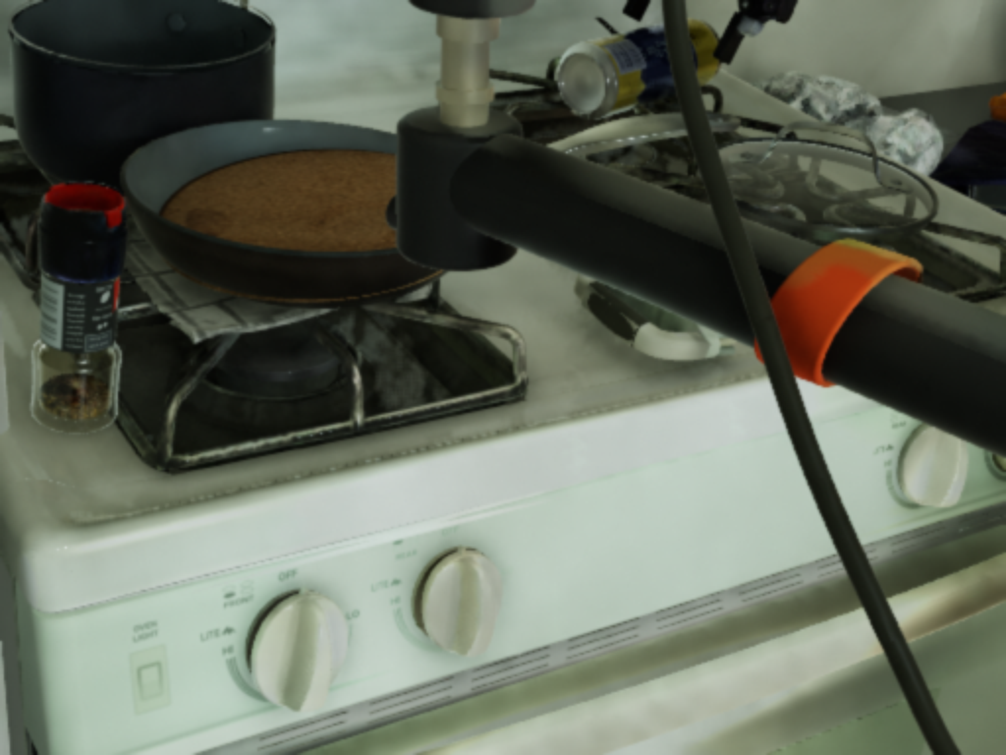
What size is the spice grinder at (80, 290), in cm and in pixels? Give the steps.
Real size ≈ 12.4 cm
Edge pixels: (74, 434), (85, 181)
Size in pixels = √((85 - 74)² + (434 - 181)²) = 253 px
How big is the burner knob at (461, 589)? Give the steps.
Real size ≈ 5.4 cm
Edge pixels: (439, 646), (477, 550)
Size in pixels = √((477 - 439)² + (646 - 550)²) = 103 px
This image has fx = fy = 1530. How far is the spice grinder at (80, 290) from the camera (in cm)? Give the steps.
Depth = focal length × real size / size in pixels = 1530 × 12.4 / 253 = 75.0 cm
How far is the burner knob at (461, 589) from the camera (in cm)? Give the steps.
Depth = focal length × real size / size in pixels = 1530 × 5.4 / 103 = 80.2 cm
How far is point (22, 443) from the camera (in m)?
0.731
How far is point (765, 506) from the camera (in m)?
0.894
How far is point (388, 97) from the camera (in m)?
1.249
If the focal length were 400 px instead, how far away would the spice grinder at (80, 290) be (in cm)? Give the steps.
Depth = focal length × real size / size in pixels = 400 × 12.4 / 253 = 19.6 cm
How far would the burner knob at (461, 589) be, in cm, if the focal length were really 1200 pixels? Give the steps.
Depth = focal length × real size / size in pixels = 1200 × 5.4 / 103 = 62.9 cm
